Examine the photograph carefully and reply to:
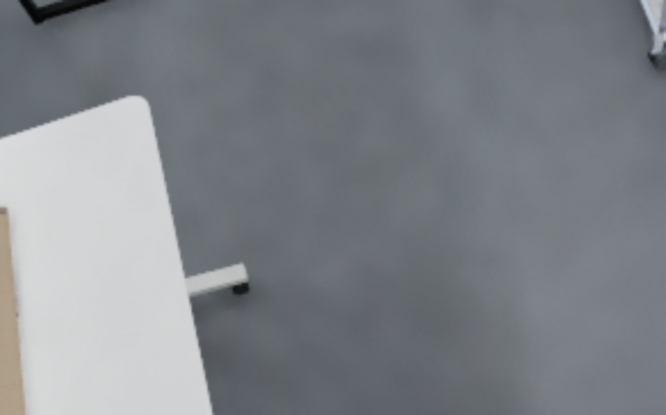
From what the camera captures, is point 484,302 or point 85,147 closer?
point 85,147

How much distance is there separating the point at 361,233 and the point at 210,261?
1.258 ft

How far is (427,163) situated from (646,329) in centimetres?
68.8

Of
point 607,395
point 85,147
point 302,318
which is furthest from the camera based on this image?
point 302,318

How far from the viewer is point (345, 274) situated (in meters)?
3.957

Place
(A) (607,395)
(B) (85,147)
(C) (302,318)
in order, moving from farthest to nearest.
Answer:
1. (C) (302,318)
2. (A) (607,395)
3. (B) (85,147)

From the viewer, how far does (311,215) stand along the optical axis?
159.49 inches

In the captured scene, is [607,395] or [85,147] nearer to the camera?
[85,147]

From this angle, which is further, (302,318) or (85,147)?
(302,318)

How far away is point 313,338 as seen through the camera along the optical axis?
389.7 cm

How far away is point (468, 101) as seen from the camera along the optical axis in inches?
161.69

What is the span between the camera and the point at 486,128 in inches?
159.86

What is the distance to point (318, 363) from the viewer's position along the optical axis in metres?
3.865

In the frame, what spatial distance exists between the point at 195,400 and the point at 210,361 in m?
0.916

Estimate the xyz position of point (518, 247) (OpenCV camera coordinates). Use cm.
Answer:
(44.0, 9.5, 389.6)

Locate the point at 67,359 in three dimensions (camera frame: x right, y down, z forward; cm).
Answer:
(-51.0, 29.2, 310.5)

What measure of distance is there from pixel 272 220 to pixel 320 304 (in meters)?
0.271

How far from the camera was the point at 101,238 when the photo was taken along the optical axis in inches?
126.34

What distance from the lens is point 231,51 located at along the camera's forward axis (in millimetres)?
4327

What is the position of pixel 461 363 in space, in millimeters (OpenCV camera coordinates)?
(297, 362, 3792)

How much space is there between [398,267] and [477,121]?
43.4 cm

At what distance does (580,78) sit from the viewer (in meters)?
4.071

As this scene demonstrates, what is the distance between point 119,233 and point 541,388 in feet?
3.592
